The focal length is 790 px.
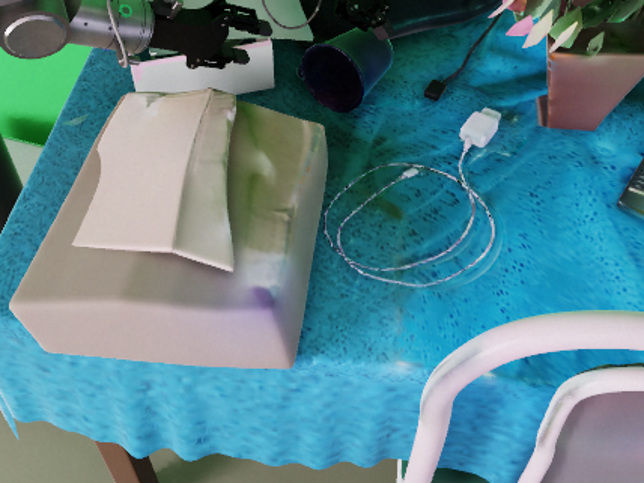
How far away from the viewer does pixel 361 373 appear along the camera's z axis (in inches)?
33.22

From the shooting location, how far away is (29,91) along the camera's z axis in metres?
1.707

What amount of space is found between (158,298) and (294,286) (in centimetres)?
14.0

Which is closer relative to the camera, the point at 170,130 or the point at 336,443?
the point at 170,130

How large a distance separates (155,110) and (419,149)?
339 millimetres

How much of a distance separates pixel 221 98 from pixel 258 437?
399 mm

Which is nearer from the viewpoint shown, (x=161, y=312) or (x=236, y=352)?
(x=161, y=312)

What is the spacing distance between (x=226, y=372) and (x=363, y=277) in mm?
182

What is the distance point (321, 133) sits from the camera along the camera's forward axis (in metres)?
0.931

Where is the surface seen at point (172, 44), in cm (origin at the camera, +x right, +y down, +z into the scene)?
(-16.2, -21.3, 82.7)

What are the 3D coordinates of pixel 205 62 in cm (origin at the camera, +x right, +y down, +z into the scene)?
(-13.5, -20.7, 88.5)

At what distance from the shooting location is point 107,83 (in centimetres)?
108.4

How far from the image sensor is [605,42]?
0.936m

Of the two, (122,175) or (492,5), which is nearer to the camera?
(122,175)

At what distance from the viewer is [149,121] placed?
2.926 feet

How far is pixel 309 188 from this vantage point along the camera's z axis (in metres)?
0.884

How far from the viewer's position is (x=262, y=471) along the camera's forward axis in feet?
5.029
